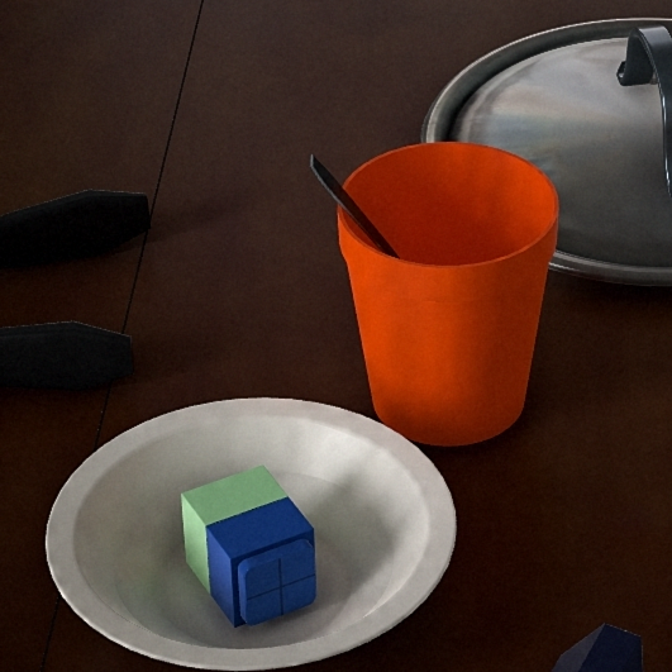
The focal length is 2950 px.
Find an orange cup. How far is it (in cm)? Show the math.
Pixel: (467, 249)
Edge pixels: (448, 142), (448, 446)
Apparent size = 446 - 142 = 304 px
Physical size ~ 11.1 cm
Depth = focal length * physical size / apparent size = 2950 * 11.1 / 304 = 107.7 cm
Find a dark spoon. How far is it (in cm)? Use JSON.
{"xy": [351, 209], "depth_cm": 104.6}
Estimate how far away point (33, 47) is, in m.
1.302
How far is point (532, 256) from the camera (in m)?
1.033
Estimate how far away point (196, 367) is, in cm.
111.9
